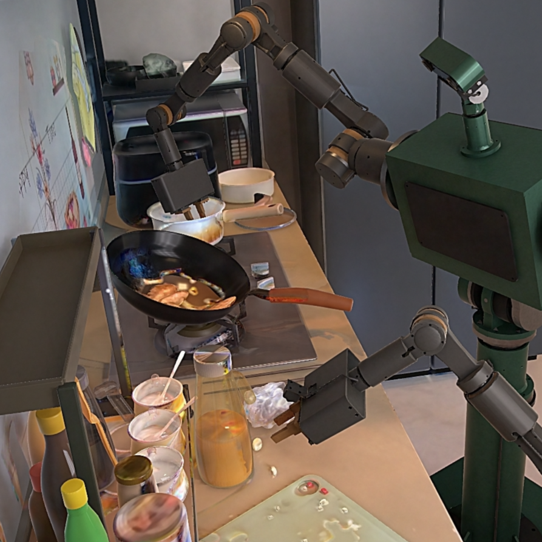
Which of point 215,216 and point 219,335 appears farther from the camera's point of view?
point 215,216

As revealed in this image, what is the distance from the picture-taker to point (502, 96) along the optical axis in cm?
232.0

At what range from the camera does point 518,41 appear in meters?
2.26

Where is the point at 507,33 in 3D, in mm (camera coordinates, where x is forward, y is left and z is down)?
(2240, -744, -748)

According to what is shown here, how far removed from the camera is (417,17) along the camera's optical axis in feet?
7.16

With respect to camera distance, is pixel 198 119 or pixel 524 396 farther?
pixel 198 119

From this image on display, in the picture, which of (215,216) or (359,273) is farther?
(359,273)

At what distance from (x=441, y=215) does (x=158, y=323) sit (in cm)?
65.3

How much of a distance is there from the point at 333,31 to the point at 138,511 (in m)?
1.69

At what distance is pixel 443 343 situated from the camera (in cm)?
102.6

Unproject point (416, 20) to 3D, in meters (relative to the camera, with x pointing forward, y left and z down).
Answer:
(2.185, -0.444, -0.768)

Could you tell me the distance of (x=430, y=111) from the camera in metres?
2.31

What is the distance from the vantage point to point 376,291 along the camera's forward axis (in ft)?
8.33

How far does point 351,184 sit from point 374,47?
43.9 cm

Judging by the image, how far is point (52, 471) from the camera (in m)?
0.79

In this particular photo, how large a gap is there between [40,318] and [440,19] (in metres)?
1.77

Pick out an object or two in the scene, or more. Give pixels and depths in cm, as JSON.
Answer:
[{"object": "green bottle", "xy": [85, 528], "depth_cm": 69.9}, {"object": "black wok", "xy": [151, 267], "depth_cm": 154.9}, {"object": "glass oil jug", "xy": [212, 417], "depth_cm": 102.7}]

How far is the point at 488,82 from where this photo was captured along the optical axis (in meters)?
2.29
